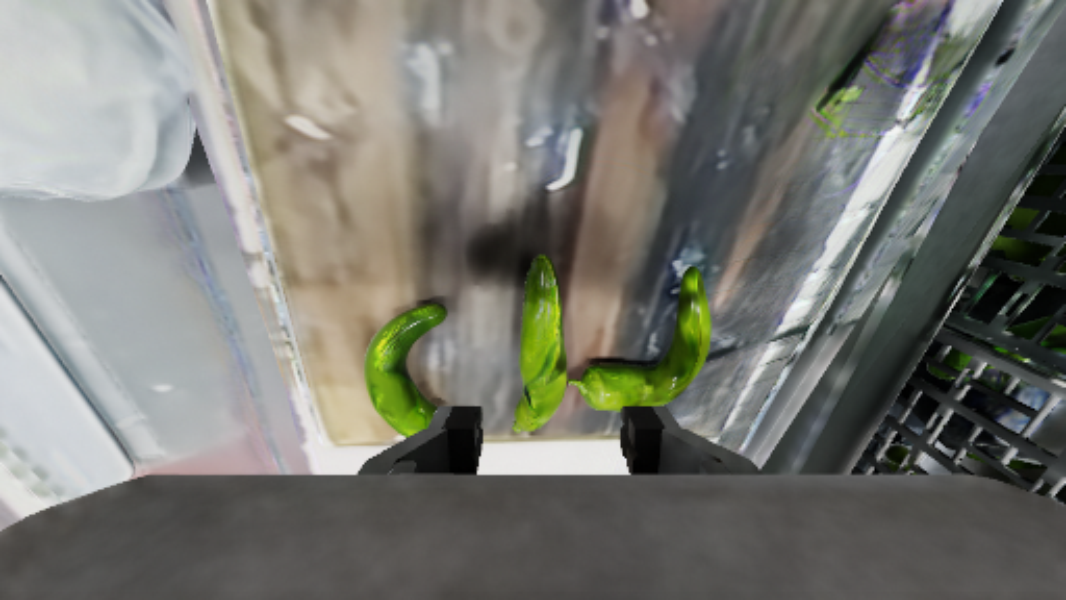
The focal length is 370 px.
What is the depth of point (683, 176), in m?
0.250
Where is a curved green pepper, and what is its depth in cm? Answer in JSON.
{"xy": [694, 315], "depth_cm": 28.2}
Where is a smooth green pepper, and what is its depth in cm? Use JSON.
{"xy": [396, 340], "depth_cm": 25.4}
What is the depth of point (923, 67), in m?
0.230
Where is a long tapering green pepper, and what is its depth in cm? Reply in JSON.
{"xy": [536, 348], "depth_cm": 26.2}
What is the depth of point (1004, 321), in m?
0.253
